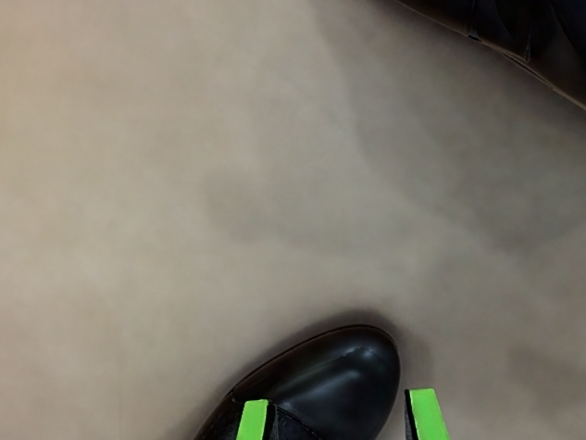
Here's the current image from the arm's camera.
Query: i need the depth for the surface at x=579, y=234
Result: 0.27 m
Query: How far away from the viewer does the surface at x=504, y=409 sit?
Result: 0.30 m
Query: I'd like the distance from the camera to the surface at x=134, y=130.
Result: 0.28 m
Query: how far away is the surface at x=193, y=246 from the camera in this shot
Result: 0.29 m
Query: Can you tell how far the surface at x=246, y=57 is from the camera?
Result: 0.27 m
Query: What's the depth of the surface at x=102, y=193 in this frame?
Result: 0.29 m
